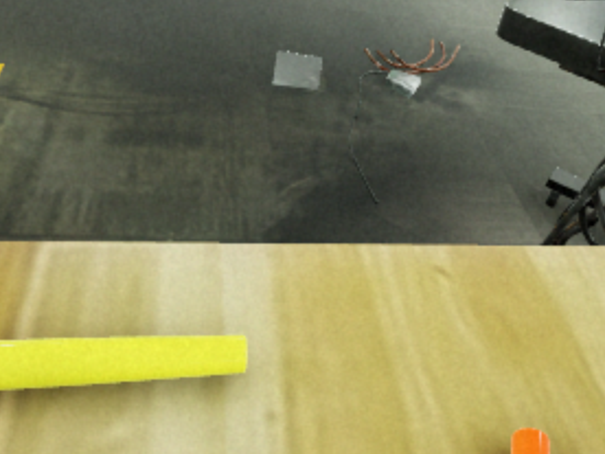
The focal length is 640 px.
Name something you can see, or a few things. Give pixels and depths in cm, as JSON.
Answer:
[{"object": "yellow marker", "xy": [3, 362], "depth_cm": 13.3}]

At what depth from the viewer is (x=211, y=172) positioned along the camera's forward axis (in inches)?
56.98

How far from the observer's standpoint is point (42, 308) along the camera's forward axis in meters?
0.156

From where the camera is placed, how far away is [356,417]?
5.60 inches

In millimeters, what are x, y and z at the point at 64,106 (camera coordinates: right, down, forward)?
(-539, -280, 1560)

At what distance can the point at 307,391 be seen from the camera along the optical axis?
0.146 m

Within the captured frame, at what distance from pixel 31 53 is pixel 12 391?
5.769 feet

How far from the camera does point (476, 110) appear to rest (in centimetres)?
184.3

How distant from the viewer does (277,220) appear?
135.4 centimetres

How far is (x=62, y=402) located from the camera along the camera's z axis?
0.138m

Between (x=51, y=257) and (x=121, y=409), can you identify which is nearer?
(x=121, y=409)

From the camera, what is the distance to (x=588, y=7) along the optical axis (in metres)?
0.374

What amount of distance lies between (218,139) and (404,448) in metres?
1.447

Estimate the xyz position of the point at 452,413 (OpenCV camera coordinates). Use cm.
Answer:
(3.5, 4.3, 14.6)

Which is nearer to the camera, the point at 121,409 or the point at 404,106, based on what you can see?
the point at 121,409

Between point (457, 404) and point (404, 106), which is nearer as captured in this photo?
point (457, 404)

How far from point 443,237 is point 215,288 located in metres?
1.258

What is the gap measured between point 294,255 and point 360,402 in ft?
0.158
